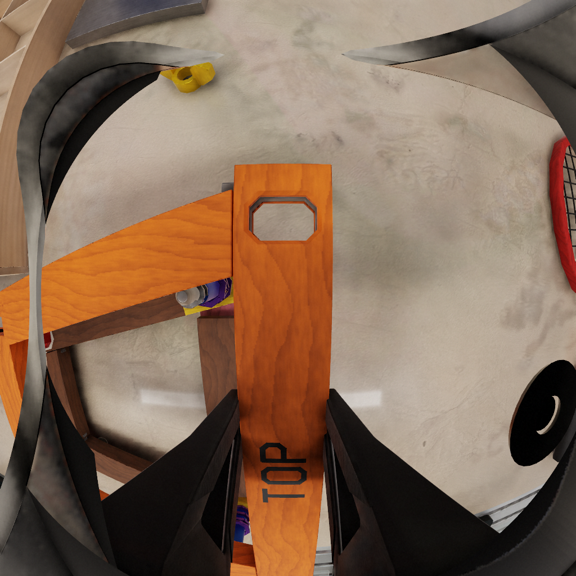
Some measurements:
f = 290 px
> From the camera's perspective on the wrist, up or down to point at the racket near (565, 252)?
Up in the wrist-cam view.
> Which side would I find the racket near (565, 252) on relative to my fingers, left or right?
Hmm, right.
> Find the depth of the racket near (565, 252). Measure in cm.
Approximately 18 centimeters.
